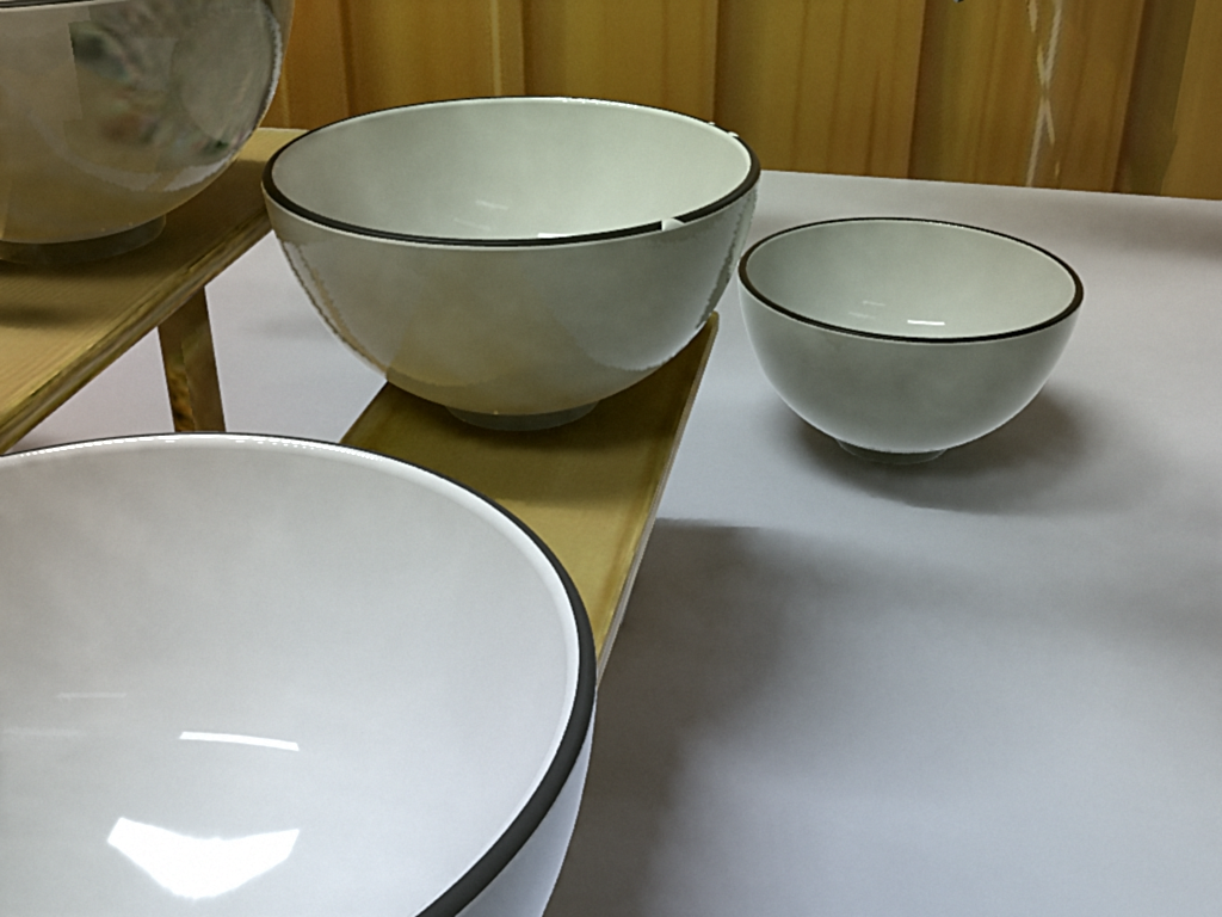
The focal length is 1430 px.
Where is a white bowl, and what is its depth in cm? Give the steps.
Location: (844, 350)
Endpoints: (749, 340), (1068, 340)
Size in the image = 1068 - 749 = 319 px
Physical size: about 10.1 cm
Depth = focal length * physical size / size in the image = 1430 * 10.1 / 319 = 45.3 cm
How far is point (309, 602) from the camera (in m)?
0.21
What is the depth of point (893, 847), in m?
0.33
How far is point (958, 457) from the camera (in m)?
0.50
